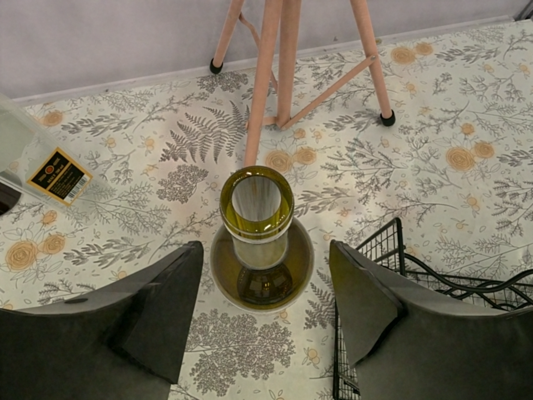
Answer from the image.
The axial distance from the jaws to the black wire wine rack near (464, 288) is 8 millimetres.
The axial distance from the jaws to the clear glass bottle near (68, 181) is 160 millimetres.
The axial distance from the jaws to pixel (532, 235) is 157 millimetres.
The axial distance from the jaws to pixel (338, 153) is 272 millimetres.
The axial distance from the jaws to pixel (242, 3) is 301 millimetres.
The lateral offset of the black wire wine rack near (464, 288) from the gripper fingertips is 125 millimetres to the right.
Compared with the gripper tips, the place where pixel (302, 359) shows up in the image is lower.
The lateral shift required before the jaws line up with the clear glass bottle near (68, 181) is 218 millimetres to the left.
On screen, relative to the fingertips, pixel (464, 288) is lower.
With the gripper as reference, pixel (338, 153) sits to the right.
